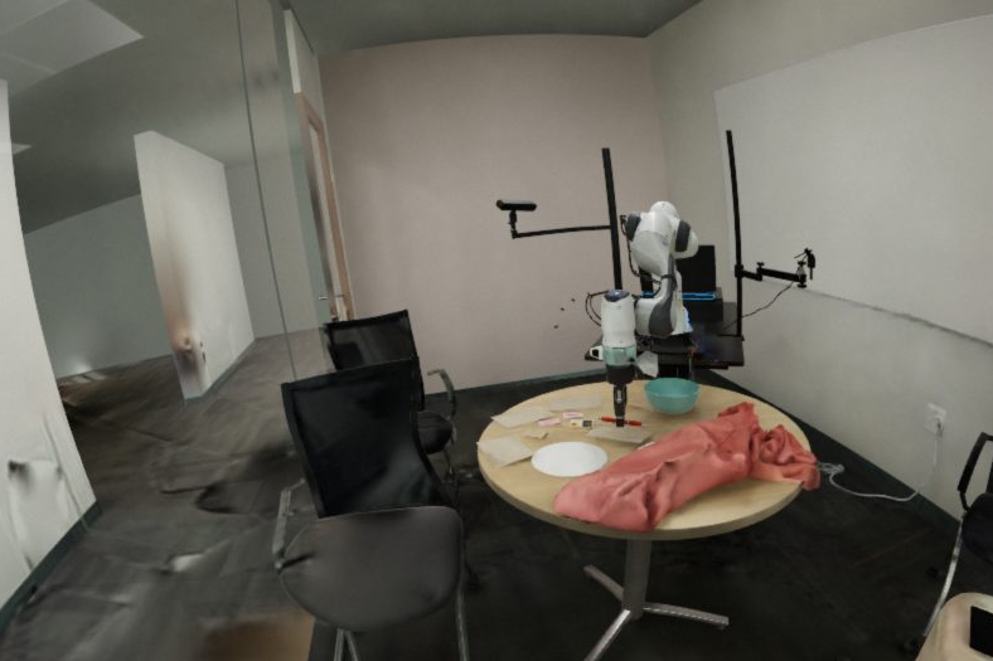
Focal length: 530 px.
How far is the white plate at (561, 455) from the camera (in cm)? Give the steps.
Real size ≈ 18.8 cm
Edges: (532, 459), (607, 459)
Size in the image = 607 − 532 = 75 px
Distance = focal length × real size ÷ size in the image = 530 × 18.8 ÷ 75 = 132.9 cm
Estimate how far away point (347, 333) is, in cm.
247.4
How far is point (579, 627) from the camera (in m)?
1.611
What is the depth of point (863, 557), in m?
1.506
